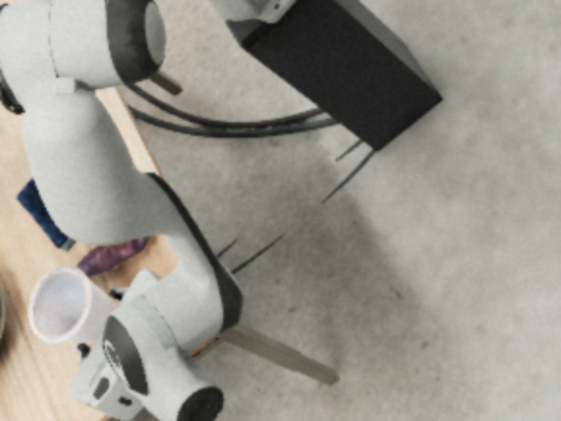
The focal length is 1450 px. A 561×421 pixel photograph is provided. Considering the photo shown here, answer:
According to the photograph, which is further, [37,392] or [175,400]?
[37,392]

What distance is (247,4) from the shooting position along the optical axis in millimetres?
2010

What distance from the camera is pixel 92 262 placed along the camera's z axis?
204.0cm

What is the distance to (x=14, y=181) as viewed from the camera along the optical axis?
2215 mm

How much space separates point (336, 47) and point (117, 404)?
646mm

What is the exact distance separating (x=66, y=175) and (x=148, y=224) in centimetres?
13.5

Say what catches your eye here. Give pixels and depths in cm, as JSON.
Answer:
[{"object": "translucent white cup", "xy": [82, 305], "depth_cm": 202.5}]

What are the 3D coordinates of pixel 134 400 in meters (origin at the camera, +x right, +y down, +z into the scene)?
(-0.191, 0.250, 1.895)

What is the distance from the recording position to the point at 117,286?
2050 mm

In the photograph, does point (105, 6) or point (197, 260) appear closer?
point (105, 6)

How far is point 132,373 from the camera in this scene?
1.76m

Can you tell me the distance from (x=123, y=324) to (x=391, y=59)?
729 millimetres

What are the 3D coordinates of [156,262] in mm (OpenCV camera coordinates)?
(-174, 73, 2028)

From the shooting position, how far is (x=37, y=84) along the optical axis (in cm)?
156.7

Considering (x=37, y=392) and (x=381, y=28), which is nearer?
(x=37, y=392)

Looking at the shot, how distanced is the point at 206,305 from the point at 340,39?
571 millimetres

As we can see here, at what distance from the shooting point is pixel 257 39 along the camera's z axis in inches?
81.01

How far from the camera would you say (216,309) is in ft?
5.82
